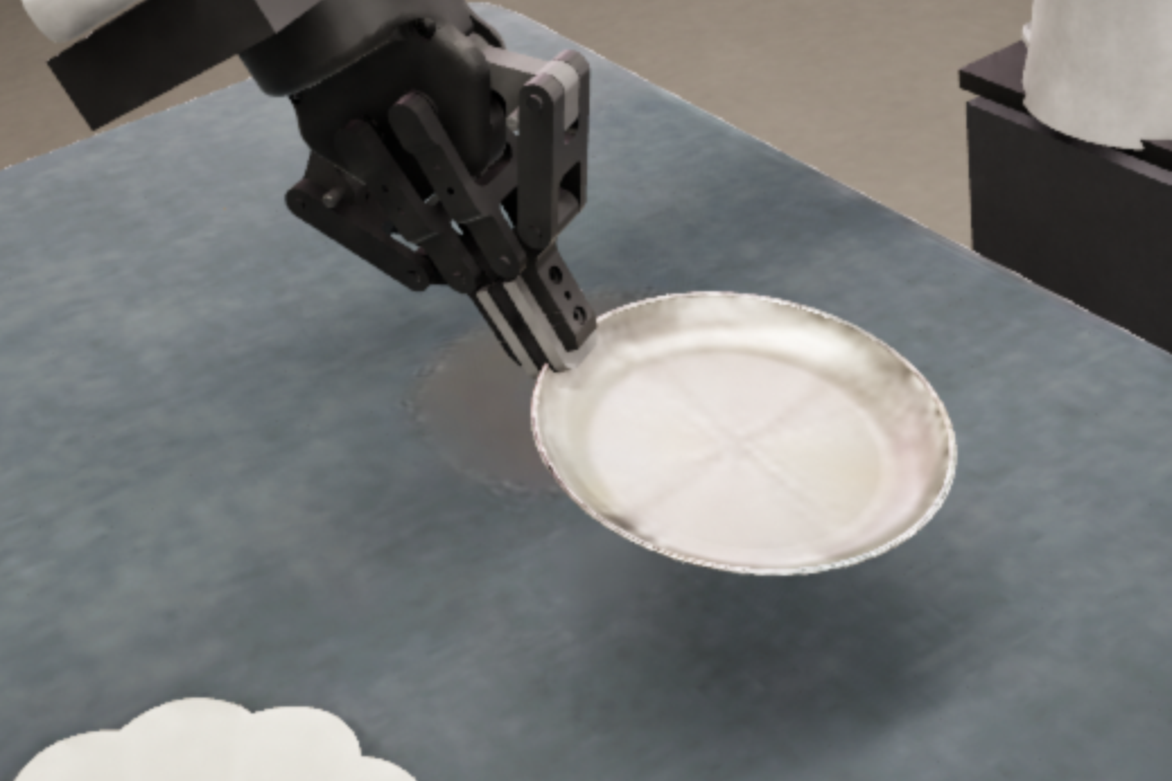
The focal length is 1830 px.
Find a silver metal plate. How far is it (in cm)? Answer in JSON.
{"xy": [728, 468], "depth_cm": 58.3}
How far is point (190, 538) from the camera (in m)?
0.750
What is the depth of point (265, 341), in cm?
87.3
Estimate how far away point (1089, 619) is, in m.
0.619
